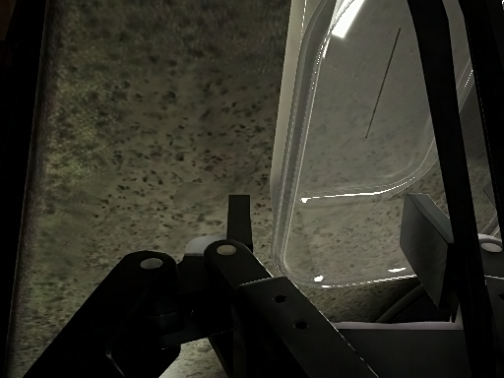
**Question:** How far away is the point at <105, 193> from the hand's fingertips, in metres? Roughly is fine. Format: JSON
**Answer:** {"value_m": 0.15}

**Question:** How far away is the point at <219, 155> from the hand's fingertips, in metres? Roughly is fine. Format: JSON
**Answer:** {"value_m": 0.11}

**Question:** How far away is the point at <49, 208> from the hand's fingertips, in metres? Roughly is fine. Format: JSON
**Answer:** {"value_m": 0.18}

